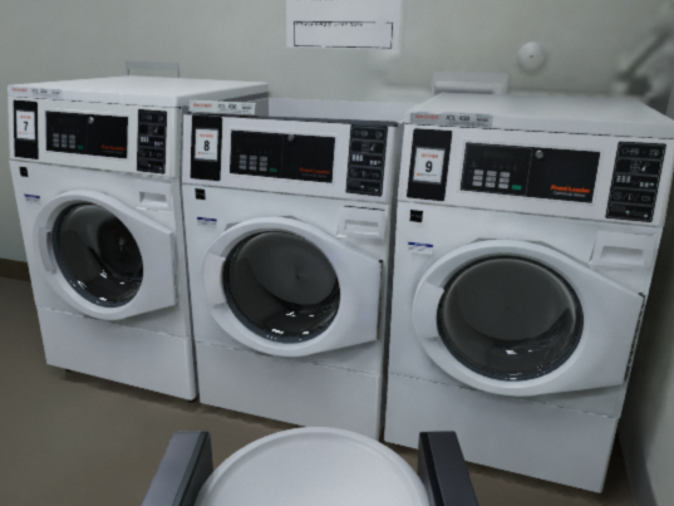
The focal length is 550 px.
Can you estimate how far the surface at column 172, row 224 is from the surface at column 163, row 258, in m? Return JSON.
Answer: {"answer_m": 0.1}
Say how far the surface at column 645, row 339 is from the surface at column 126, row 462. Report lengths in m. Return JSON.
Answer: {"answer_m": 1.8}
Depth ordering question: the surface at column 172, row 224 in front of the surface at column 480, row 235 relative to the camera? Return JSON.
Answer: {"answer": false}
